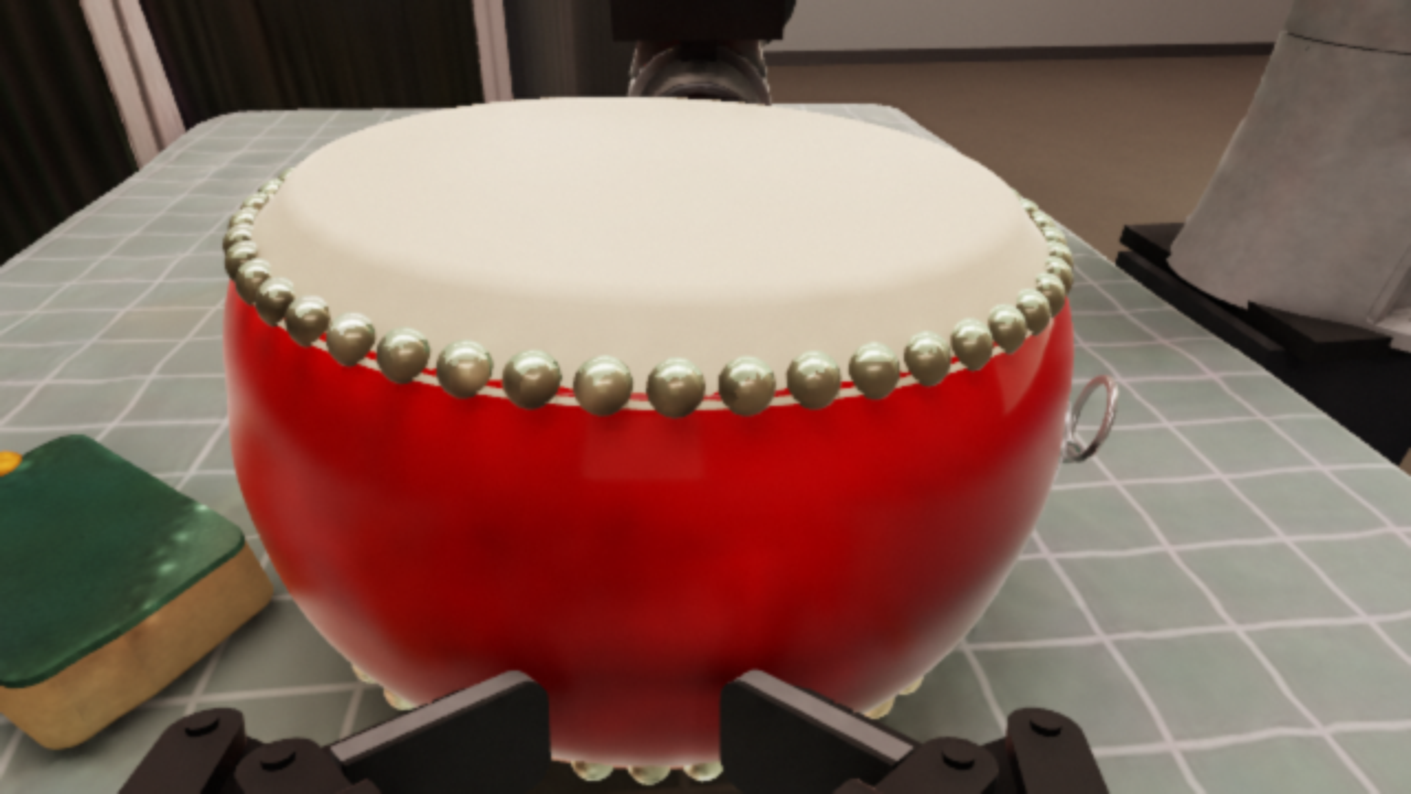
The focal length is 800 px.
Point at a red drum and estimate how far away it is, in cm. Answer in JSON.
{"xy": [733, 395], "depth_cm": 13.9}
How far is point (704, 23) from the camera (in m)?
0.417
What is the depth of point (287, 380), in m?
0.159
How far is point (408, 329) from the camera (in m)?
0.144
